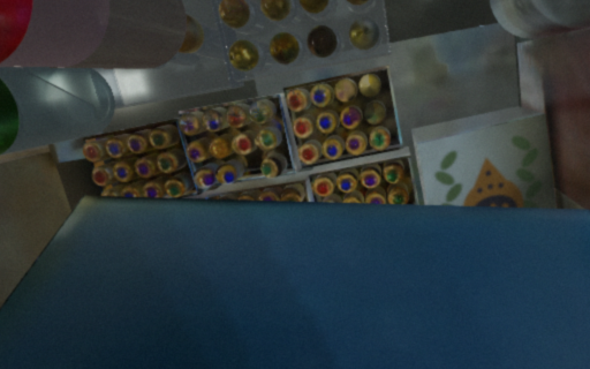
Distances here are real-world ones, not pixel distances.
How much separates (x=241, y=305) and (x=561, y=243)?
33 mm

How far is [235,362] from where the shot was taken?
40 millimetres

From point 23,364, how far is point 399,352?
0.095ft

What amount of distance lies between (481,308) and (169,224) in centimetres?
3.2

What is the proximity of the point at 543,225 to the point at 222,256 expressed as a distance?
0.034m

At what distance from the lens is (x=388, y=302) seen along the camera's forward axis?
4.5cm

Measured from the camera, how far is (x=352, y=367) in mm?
39

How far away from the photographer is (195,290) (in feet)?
0.155

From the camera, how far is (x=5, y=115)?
5.82 inches

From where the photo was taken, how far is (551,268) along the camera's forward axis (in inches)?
1.86

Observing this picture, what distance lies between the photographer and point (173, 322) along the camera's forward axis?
44 mm

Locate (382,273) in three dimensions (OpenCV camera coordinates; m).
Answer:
(0.008, 0.008, 0.048)

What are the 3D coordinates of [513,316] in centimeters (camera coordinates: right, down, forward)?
(1.9, 1.1, 4.2)

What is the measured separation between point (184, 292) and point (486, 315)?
27 mm

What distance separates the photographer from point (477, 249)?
0.165 feet

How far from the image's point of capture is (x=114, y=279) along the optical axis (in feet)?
0.161

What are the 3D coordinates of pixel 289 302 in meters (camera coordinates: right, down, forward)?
(0.000, 0.010, 0.045)
